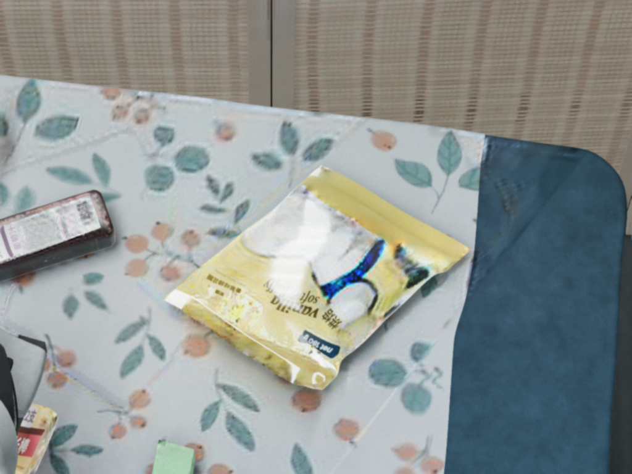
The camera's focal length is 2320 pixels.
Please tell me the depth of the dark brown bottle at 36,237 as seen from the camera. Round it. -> 231 centimeters
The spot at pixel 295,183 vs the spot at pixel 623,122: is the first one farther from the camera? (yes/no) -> no
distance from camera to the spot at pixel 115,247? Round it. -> 236 centimeters
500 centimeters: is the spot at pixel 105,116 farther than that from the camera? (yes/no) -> no
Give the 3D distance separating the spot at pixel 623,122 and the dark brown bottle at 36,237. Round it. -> 94 centimeters
